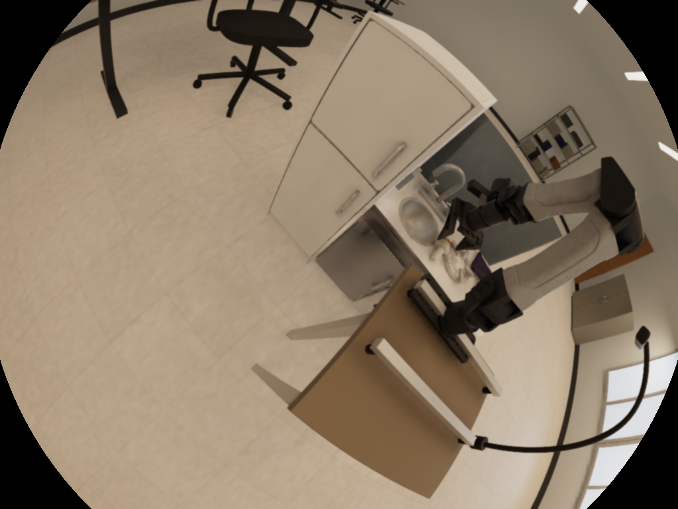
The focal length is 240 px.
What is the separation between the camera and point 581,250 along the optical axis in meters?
0.22

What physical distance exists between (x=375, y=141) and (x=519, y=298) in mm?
421

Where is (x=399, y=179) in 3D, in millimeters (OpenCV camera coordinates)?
(136, -168, 519)

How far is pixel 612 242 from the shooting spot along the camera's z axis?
0.18 metres

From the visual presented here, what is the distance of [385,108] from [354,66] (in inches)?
4.55

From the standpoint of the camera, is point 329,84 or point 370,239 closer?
point 329,84

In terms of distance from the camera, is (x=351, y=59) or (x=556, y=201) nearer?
(x=556, y=201)

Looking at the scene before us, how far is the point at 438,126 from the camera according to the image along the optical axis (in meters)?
0.39

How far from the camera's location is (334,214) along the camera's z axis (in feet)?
2.42

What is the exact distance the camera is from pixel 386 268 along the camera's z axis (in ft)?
2.42

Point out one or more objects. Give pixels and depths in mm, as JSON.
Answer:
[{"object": "white door", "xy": [313, 191], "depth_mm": 732}, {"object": "spout", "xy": [448, 167], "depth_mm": 619}, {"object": "cupboard door", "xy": [354, 258], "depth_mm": 810}, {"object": "sink bowl", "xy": [413, 220], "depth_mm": 757}]

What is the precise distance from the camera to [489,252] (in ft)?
2.74

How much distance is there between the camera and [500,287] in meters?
0.32

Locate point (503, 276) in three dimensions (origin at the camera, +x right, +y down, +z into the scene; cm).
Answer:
(26.3, 3.6, 33.0)

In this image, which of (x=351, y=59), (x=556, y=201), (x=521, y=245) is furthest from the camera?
(x=521, y=245)

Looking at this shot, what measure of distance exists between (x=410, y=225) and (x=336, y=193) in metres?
0.26

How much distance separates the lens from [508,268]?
32.9 centimetres

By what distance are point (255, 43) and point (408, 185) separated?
95.4cm
